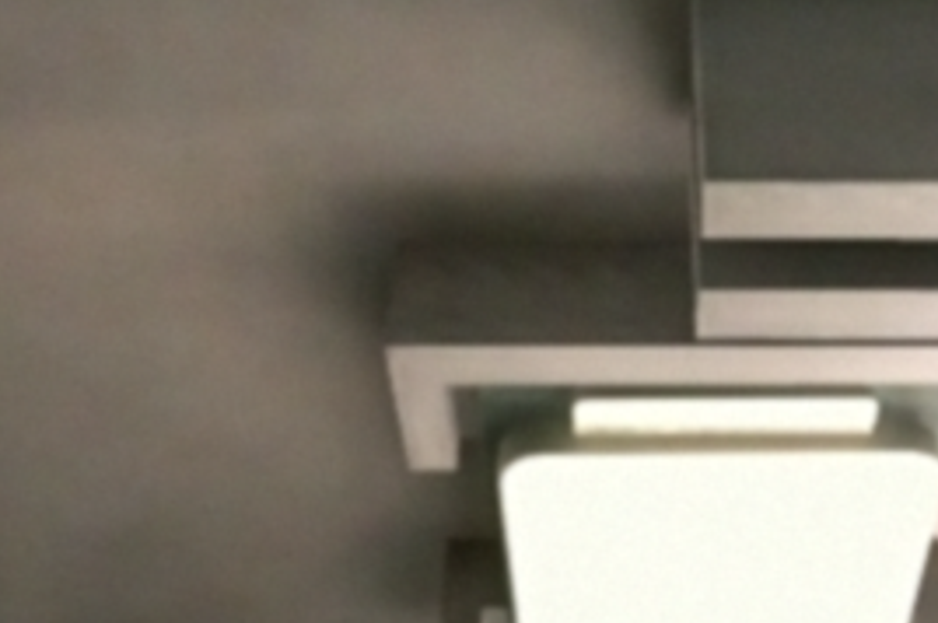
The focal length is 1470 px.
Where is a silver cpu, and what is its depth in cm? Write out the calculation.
Location: (659, 554)
Opposite edges: (497, 530), (931, 530)
Span in the image = 931 − 497 = 434 px
Physical span ≈ 4.3 cm
Depth = focal length × physical span / span in the image = 1470 × 4.3 / 434 = 14.6 cm
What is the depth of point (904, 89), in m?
0.104
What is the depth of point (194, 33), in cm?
11.8
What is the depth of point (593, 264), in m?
0.134
